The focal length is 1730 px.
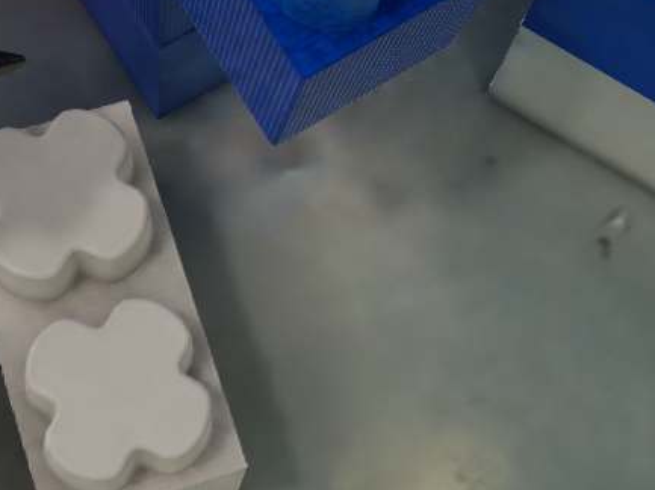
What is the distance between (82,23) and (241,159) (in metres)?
0.18

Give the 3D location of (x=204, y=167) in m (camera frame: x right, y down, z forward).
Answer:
(-0.104, -0.066, 1.468)

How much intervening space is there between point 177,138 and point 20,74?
14.6 cm

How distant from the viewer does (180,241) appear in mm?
1448

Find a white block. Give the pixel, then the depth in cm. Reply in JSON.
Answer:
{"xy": [124, 416], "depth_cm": 119.3}

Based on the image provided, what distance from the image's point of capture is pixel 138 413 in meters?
1.20

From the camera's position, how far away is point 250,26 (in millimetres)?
1056

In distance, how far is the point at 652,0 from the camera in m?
1.23

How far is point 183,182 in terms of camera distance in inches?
57.58

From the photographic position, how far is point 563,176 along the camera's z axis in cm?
150.0

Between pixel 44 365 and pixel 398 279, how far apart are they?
36.9 cm

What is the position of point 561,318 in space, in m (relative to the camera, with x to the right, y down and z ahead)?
(0.197, 0.061, 1.463)

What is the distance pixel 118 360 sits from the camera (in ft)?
3.95

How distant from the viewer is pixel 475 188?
1.49 m
